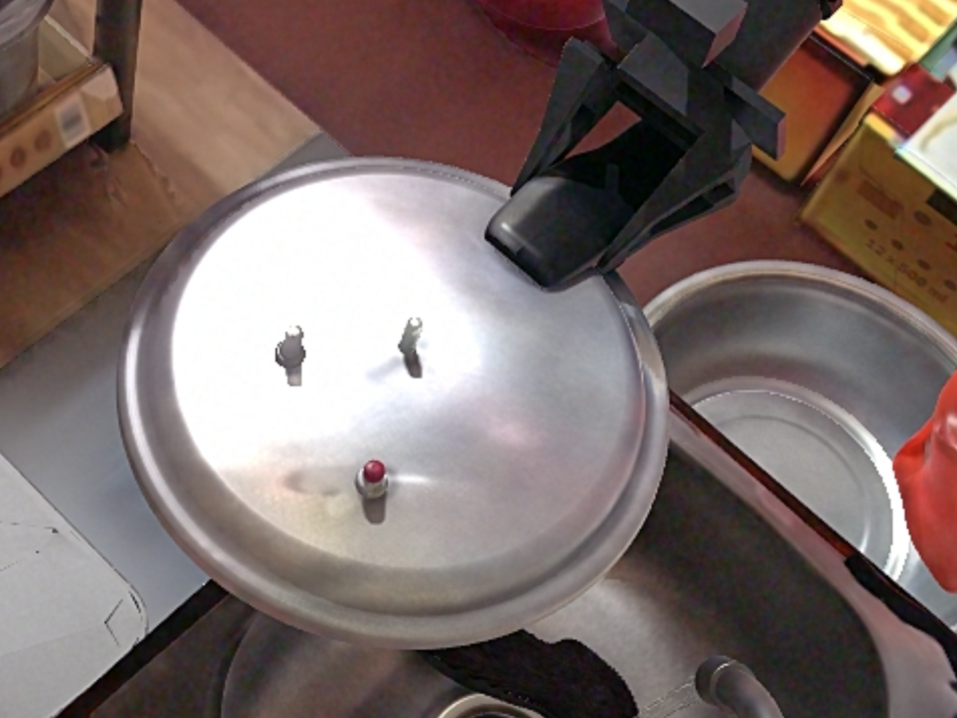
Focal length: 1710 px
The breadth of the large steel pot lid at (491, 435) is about 9.8 inches.
